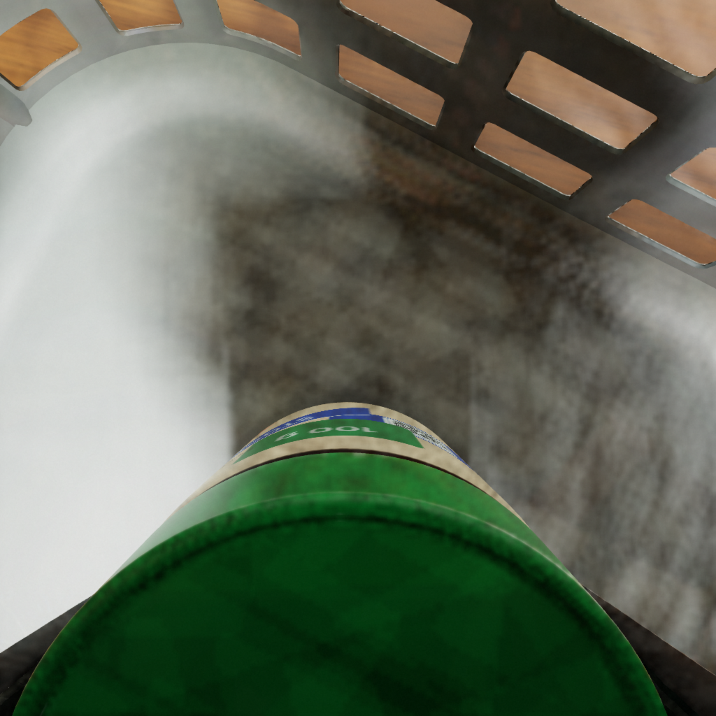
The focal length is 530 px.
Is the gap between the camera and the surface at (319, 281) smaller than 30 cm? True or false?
true
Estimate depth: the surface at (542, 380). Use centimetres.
14.5 cm
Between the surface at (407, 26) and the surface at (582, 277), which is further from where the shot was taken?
the surface at (407, 26)
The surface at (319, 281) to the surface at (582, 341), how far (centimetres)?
7.3 cm
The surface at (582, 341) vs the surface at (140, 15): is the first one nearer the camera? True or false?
true
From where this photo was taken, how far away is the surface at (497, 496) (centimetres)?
7.2 cm
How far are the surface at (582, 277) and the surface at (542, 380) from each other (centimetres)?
2.9 cm
